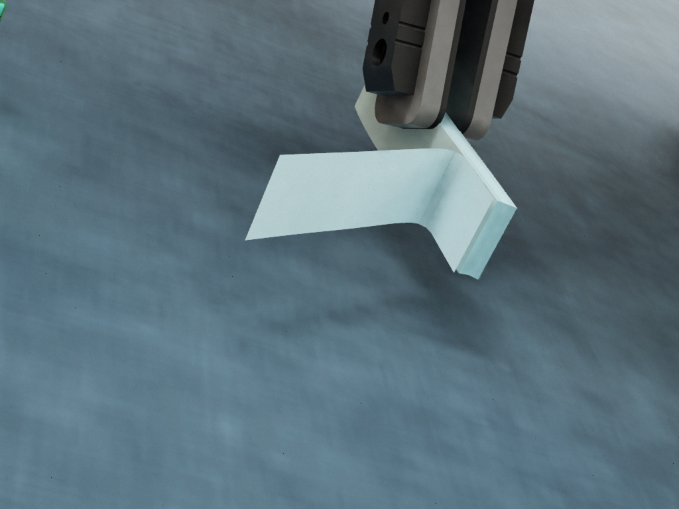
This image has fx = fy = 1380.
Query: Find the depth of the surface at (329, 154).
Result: 27.0 cm
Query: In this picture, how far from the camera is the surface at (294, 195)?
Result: 27.0 cm
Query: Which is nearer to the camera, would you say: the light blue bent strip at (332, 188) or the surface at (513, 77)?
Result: the light blue bent strip at (332, 188)
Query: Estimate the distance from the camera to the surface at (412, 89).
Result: 31.0 cm
